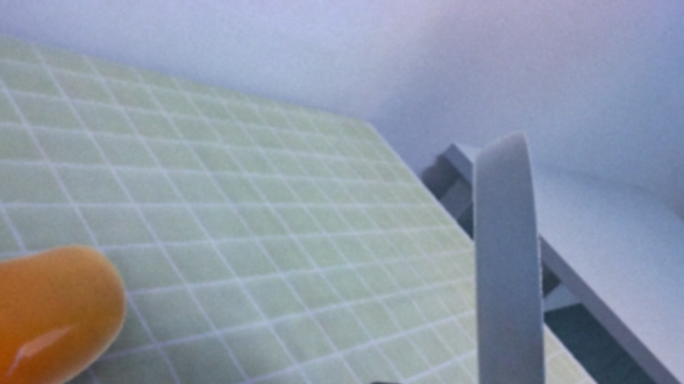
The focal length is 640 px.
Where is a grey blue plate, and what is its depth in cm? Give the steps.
Location: (509, 211)
Edges: (475, 318), (543, 317)
Apparent size = sqrt((543 - 475)^2 + (318 - 317)^2) = 68 px
True size: about 2.4 cm
Depth = focal length * true size / apparent size = 640 * 2.4 / 68 = 22.6 cm
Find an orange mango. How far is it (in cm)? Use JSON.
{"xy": [42, 330], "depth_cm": 26.8}
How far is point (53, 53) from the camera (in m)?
0.54
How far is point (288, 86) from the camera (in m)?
0.75
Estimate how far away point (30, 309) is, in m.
0.27
